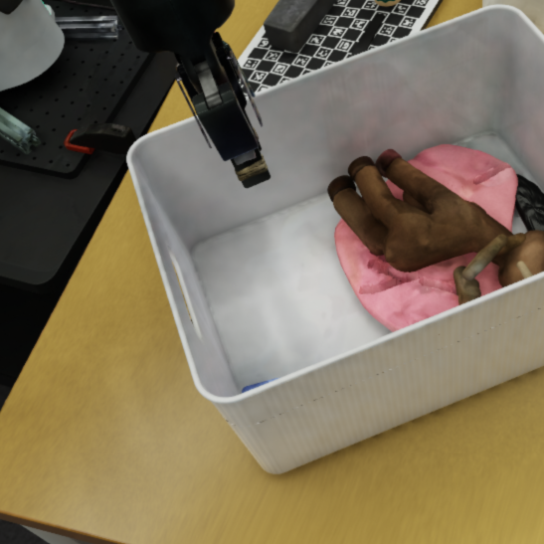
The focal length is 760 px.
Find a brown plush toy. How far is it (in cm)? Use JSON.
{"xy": [420, 231], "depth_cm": 68.6}
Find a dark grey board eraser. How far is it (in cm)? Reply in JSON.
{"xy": [300, 20], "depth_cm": 92.9}
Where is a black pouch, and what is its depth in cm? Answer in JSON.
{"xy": [535, 199], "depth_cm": 75.3}
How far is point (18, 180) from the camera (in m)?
0.983
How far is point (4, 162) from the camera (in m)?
0.993
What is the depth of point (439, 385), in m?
0.621
